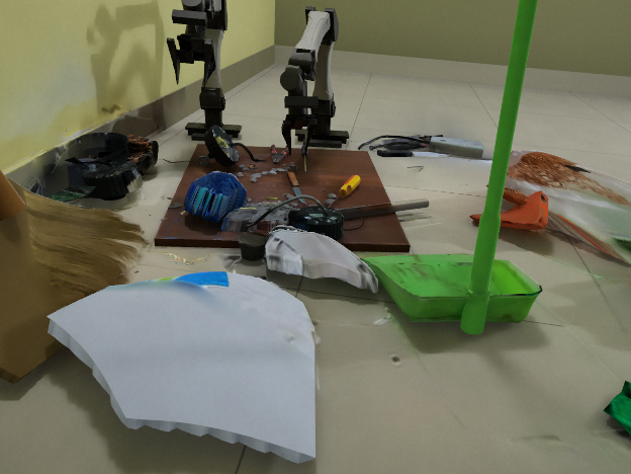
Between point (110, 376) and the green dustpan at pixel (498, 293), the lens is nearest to point (110, 376).
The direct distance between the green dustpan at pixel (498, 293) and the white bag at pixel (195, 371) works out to 631 mm.
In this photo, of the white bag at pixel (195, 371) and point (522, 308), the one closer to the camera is the white bag at pixel (195, 371).
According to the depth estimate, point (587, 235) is 1223 mm from the camera.
